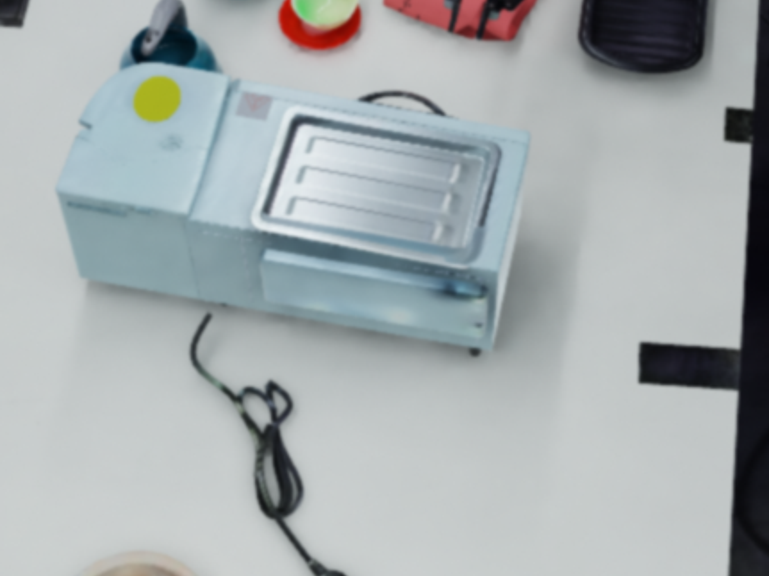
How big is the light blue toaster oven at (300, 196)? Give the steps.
Actual size ≈ 46.0 cm
Edge pixels: (69, 150), (515, 239)
Size in the image = √((515 - 69)² + (239 - 150)²) = 455 px
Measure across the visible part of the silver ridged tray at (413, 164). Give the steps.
Actual size ≈ 23.2 cm
Edge pixels: (265, 164), (488, 207)
Size in the image = √((488 - 265)² + (207 - 164)²) = 227 px
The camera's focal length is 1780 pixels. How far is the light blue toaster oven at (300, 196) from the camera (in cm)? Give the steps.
Depth = focal length · actual size / size in the image = 1780 · 46.0 / 455 = 180.0 cm
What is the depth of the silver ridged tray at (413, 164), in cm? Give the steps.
Depth = focal length · actual size / size in the image = 1780 · 23.2 / 227 = 181.9 cm
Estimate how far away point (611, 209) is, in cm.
206.2
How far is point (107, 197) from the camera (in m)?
1.77
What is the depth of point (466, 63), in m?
2.16
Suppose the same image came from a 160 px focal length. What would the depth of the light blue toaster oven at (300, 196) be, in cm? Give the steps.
Depth = focal length · actual size / size in the image = 160 · 46.0 / 455 = 16.2 cm
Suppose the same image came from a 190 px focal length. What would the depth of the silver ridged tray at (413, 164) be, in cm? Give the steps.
Depth = focal length · actual size / size in the image = 190 · 23.2 / 227 = 19.4 cm
